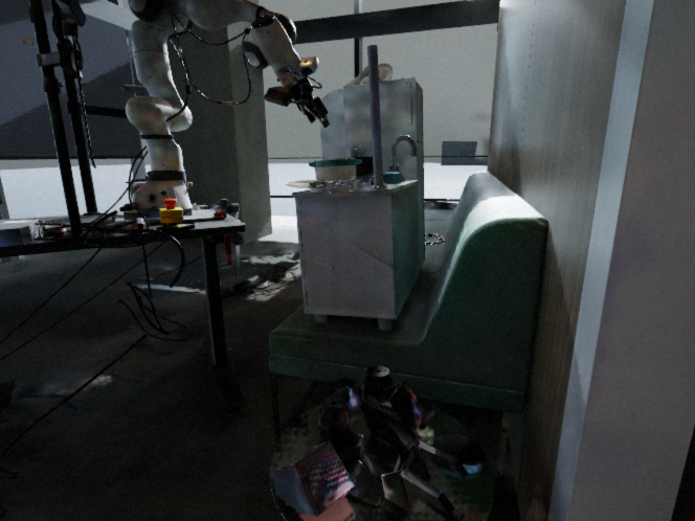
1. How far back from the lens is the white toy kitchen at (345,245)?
Close to 113.3 cm.
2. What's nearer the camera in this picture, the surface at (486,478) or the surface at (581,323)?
It looks like the surface at (581,323) is nearer.
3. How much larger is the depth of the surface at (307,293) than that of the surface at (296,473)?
About 55.7 cm further away.
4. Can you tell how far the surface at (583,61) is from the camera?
Depth: 71.1 cm.
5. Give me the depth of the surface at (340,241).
It's 113.5 cm away.
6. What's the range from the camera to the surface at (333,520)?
Maybe 64.9 cm.
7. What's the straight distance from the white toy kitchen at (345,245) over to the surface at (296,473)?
Approximately 63.2 cm.
